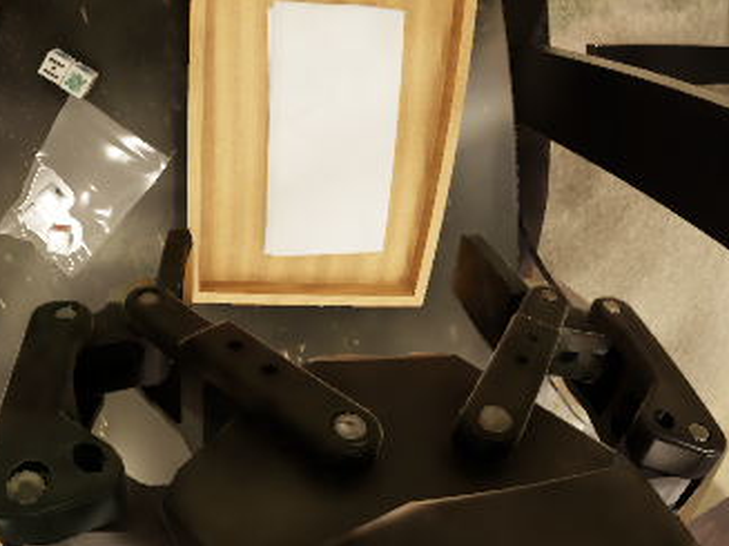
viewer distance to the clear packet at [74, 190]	0.293 m
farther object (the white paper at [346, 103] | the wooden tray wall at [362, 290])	The wooden tray wall
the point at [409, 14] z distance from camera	0.301 m
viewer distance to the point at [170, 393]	0.115 m
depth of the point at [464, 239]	0.169 m
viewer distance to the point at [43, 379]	0.081 m
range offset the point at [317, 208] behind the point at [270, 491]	0.271 m
